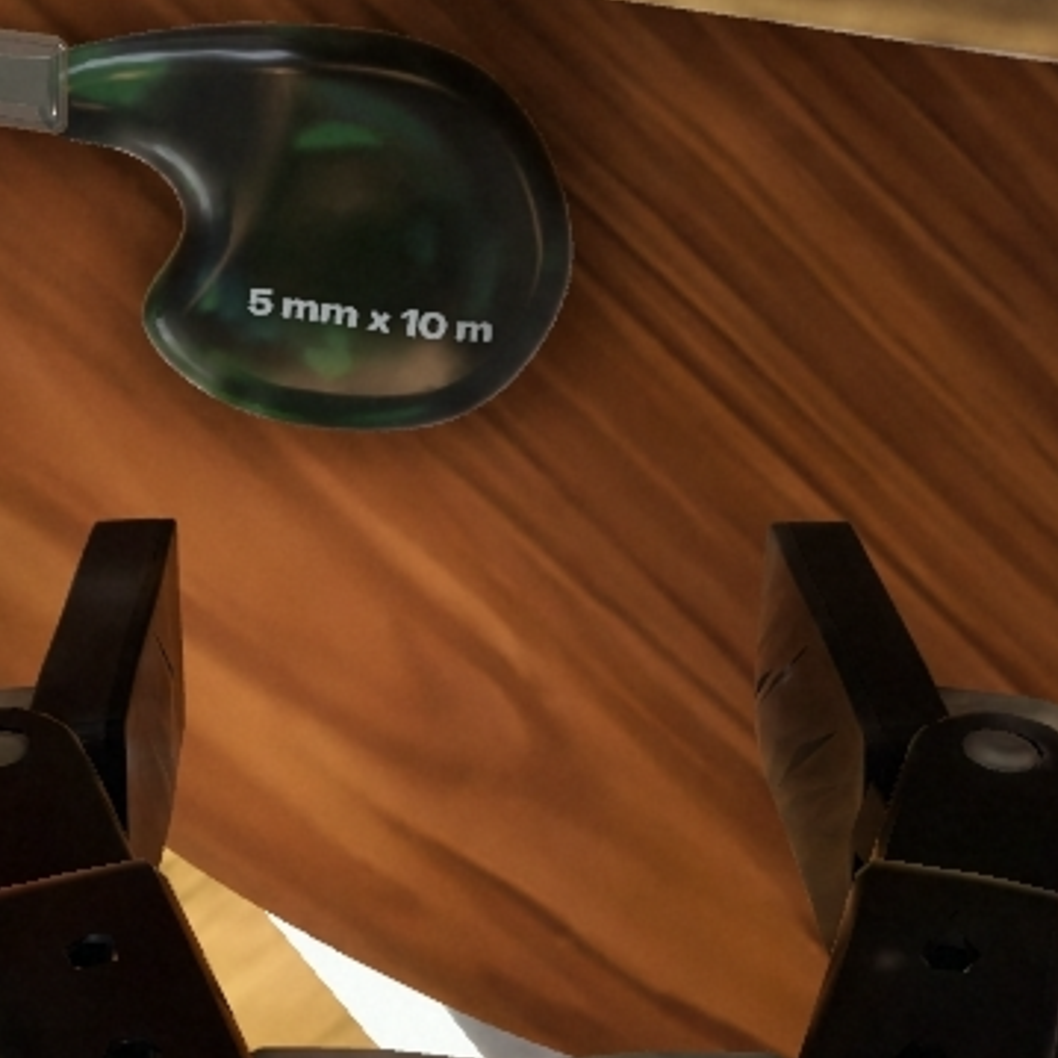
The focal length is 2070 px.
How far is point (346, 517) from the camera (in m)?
0.281
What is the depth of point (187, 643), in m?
0.283
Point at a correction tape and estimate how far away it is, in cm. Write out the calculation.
Pixel: (425, 195)
Edges: (241, 24), (241, 408)
Size in pixels = 408 − 24 = 384 px
True size ≈ 4.7 cm
Depth = focal length × true size / size in pixels = 2070 × 4.7 / 384 = 25.3 cm
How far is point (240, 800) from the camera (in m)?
0.290
